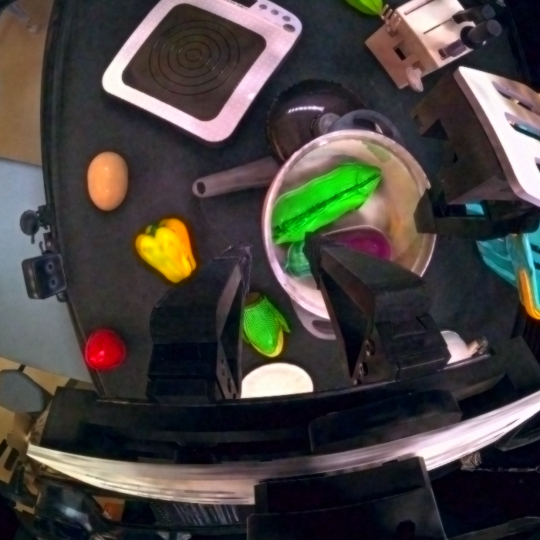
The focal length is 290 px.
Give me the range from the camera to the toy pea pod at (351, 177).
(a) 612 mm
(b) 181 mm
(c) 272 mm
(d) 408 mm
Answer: b
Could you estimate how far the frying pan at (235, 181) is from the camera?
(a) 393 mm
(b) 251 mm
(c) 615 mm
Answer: b
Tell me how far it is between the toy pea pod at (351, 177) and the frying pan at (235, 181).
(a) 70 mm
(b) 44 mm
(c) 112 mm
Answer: c
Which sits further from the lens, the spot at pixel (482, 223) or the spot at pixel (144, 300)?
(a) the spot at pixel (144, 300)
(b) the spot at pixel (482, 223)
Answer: a
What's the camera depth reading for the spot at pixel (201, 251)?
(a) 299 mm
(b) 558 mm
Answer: a
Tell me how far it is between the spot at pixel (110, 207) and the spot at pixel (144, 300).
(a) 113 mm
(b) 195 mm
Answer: a
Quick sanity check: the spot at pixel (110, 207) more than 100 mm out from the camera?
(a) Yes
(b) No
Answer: a
